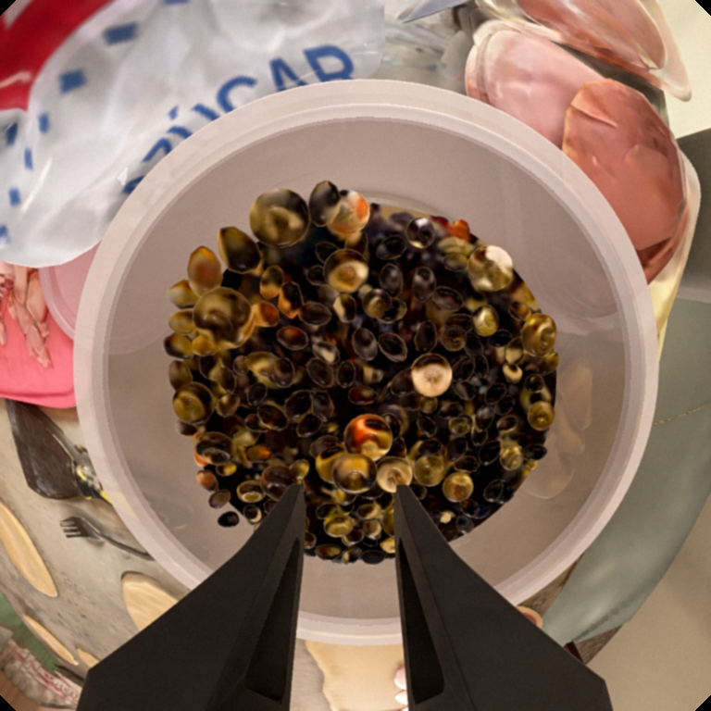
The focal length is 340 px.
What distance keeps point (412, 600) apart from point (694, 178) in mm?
295

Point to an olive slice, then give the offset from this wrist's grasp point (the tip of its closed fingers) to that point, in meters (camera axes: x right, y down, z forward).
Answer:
(367, 442), offset (0.006, -0.010, 0.025)

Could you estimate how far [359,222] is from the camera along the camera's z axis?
0.358 feet

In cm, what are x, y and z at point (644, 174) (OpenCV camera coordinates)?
(15.6, -9.8, 11.7)

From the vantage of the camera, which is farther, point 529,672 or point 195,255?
point 195,255

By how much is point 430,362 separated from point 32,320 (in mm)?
262

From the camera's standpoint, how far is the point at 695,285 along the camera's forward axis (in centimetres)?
19.4

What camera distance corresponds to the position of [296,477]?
126 millimetres

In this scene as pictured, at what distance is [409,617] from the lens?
6.8 centimetres

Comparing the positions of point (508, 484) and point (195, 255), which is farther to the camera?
point (508, 484)

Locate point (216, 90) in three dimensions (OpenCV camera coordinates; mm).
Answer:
(-35, -66, 61)

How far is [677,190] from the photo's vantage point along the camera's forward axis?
0.382 ft

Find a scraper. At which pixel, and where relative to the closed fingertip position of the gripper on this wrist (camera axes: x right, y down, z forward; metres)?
[50, 467], offset (-0.265, 0.056, 0.105)

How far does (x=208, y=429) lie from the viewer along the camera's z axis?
14.0 centimetres

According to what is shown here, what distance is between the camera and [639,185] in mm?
118

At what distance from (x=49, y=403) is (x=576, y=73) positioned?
0.41m

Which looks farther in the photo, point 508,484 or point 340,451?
point 508,484

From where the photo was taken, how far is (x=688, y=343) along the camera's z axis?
111.9 cm

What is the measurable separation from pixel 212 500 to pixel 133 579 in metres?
0.24
